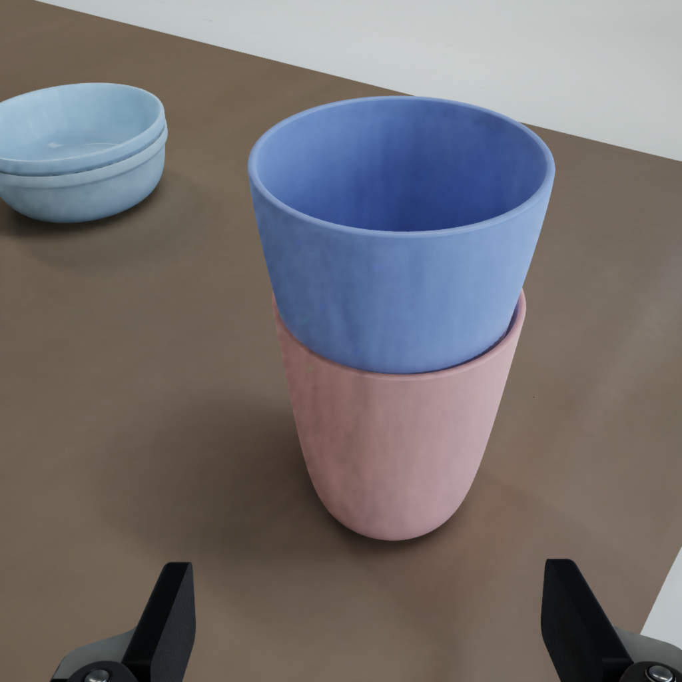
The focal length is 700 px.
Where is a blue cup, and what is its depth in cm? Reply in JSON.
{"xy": [350, 188], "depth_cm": 23.5}
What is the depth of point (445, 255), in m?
0.163
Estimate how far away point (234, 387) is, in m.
0.329
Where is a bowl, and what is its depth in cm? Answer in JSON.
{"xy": [74, 203], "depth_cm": 42.1}
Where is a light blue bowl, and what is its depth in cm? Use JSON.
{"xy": [103, 124], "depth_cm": 49.9}
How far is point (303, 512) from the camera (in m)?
0.275
